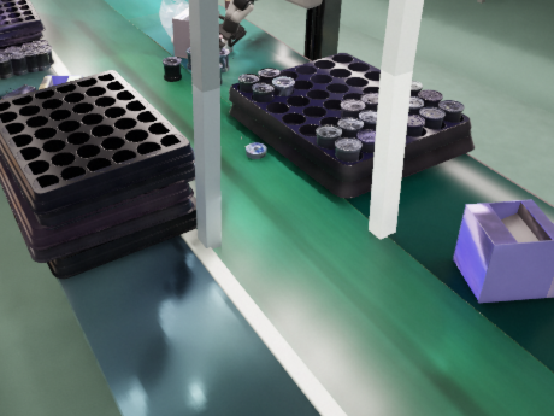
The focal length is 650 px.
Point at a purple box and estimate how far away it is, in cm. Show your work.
Position in the image: (494, 264)
Edge pixels: (507, 201), (515, 300)
Apparent size = √((515 − 507)² + (300 − 201)²) = 99 px
Actual size ≈ 22.1 cm
Depth = focal length × actual size / apparent size = 650 × 22.1 / 99 = 145.1 cm
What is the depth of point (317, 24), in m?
2.75
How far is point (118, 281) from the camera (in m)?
1.57
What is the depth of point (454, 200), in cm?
177.6
